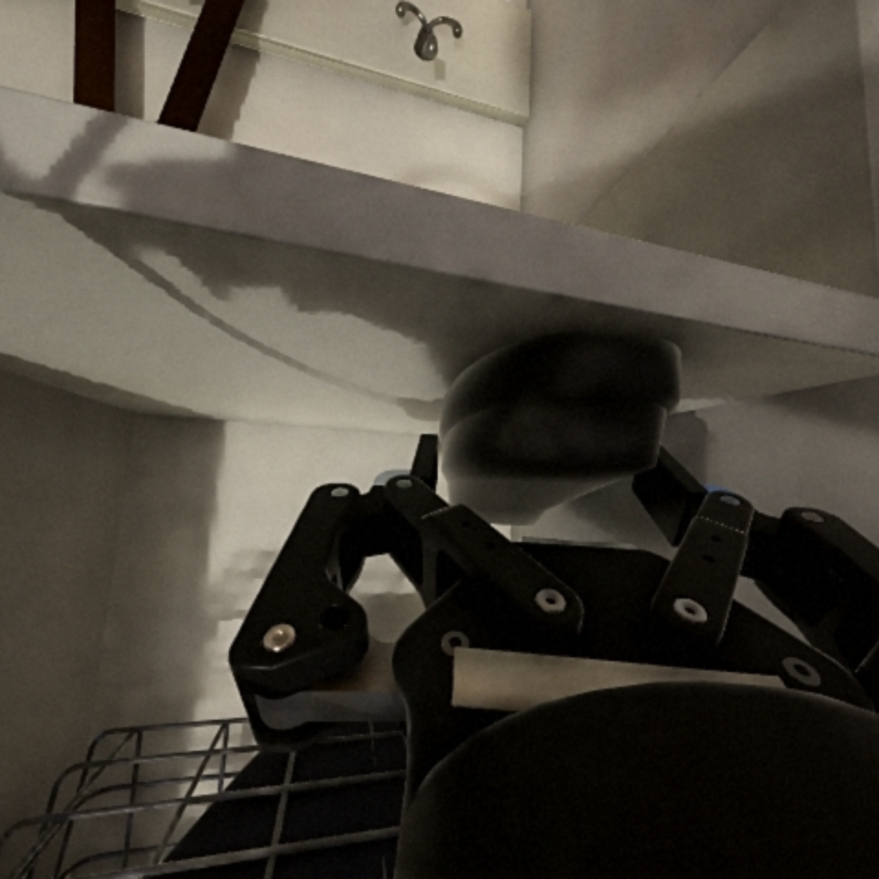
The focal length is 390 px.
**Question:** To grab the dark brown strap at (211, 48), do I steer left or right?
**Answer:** The dark brown strap at (211, 48)? left.

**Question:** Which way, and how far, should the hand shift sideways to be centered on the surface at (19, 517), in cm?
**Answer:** Roughly 28 centimetres to the left.

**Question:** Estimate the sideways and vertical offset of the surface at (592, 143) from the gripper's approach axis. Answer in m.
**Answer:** Go 0.07 metres to the right and 0.16 metres up.

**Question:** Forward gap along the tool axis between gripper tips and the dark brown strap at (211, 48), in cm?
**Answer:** Estimated 27 centimetres.

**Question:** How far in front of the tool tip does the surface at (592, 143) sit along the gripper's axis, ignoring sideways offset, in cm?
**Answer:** Looks like 23 centimetres.

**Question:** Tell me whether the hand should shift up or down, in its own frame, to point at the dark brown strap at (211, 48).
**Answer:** It's up.

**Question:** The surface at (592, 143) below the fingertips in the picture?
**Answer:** No.

